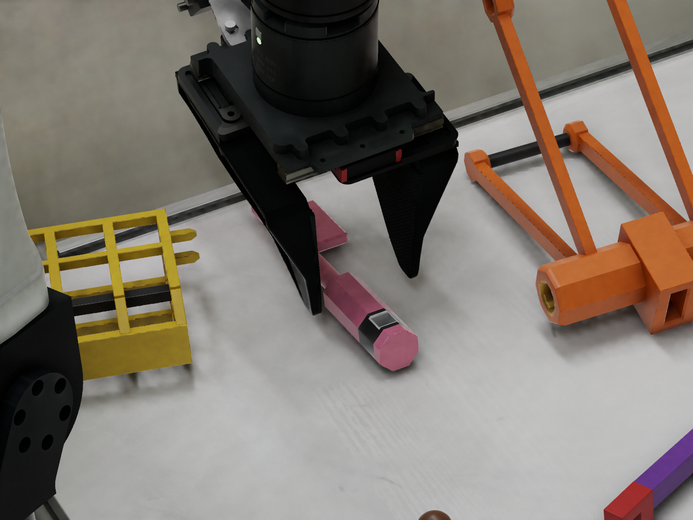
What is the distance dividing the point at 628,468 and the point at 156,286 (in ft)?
0.78

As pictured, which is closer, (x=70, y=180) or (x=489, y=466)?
(x=489, y=466)

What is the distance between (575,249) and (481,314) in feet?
0.22

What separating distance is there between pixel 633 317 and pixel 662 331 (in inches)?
0.71

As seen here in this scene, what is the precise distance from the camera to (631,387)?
123.1 centimetres

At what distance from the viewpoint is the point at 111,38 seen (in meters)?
1.37

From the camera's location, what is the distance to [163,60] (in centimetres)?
139.5

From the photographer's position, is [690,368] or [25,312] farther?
[690,368]

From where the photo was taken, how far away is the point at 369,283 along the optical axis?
1314 mm

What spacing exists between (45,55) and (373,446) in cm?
28.9

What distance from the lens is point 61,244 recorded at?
139.1cm

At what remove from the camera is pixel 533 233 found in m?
1.31

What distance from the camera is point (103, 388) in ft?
4.14

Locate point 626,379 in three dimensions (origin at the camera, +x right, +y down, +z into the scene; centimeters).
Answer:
(12.8, 5.4, 123.6)

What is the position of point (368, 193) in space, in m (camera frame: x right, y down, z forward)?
(0.011, -0.034, 1.379)

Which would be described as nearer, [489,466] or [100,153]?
[489,466]

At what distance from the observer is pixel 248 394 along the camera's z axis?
1.25 meters
